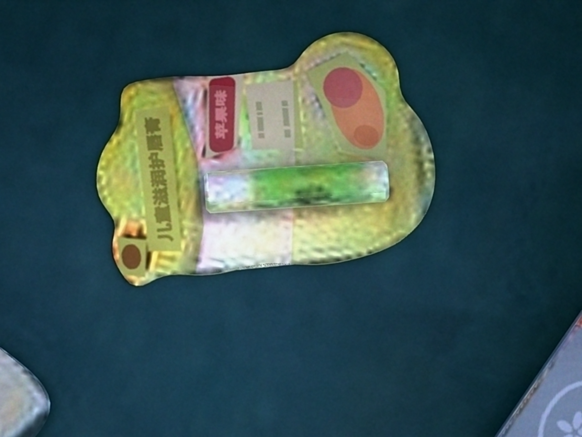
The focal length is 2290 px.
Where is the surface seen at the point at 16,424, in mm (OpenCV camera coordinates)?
(-104, 78, 871)

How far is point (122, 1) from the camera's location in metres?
0.916

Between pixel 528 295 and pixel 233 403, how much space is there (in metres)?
0.123

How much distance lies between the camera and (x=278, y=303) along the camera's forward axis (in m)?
0.893

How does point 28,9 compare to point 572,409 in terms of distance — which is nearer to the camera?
point 572,409

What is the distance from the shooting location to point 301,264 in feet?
2.941

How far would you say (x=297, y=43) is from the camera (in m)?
0.914

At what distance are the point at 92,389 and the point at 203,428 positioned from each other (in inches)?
1.79

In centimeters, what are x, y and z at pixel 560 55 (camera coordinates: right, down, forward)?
(10.8, -6.5, 91.4)

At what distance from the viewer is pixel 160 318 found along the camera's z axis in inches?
35.09

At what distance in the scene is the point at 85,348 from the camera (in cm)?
88.9

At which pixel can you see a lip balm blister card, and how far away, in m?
(297, 135), 0.903 m

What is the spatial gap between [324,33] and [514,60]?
0.077 m

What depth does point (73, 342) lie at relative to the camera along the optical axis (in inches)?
35.00

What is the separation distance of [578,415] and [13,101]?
0.254 meters

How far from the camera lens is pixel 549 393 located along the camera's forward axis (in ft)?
2.776

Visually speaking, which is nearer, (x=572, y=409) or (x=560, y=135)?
(x=572, y=409)
